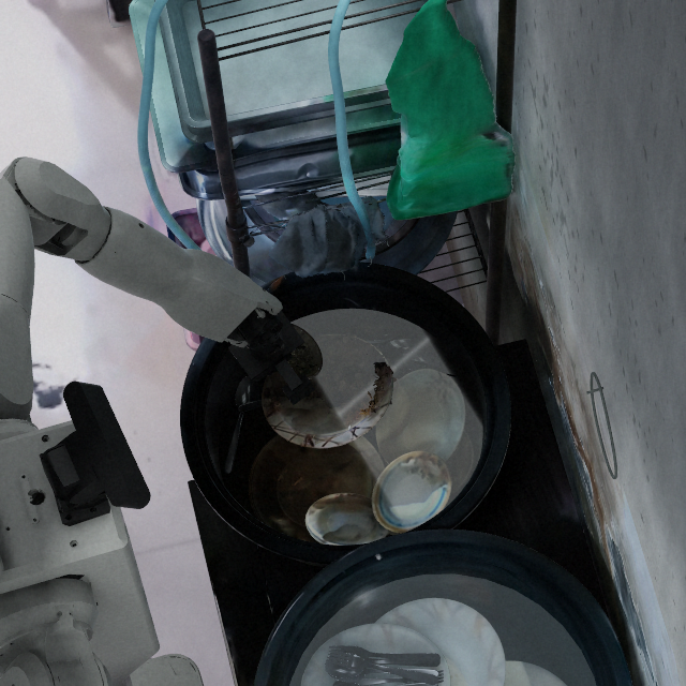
Checking the metal wire rack at pixel (483,267) against the pole at pixel (214,106), the farther from the camera turns out to be the metal wire rack.
The green plastic bag at pixel (445,94) has a depth from the camera of 3.9 meters.
As the crow flies, the pole at pixel (214,106) to the point at (466,114) is 0.4 meters.
The range from the camera to the light blue hose at pixel (177,230) is 4.4 meters.
Looking through the camera, the point at (466,114) is about 4.0 meters away.
The distance from the metal wire rack at pixel (483,267) to the green plastic bag at pixel (445,94) is 0.8 meters.
